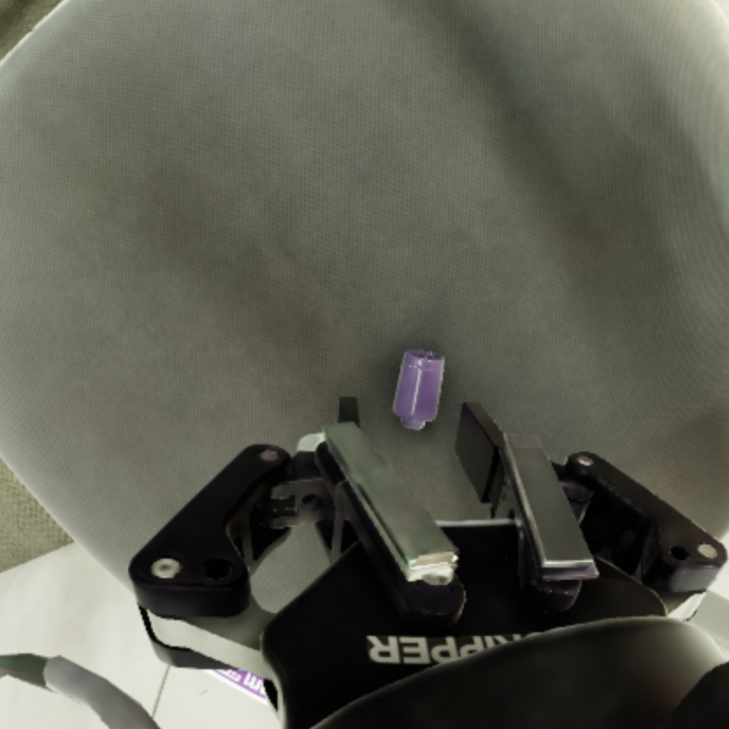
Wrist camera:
In the left-right direction, point (548, 382) is displaced from the claw by 7 centimeters to the right.
To point right at point (520, 32), the image-frame shift for the gripper is up.
Depth-wise, along the approach, point (548, 382) lies in front of the fingers by 2 centimeters.
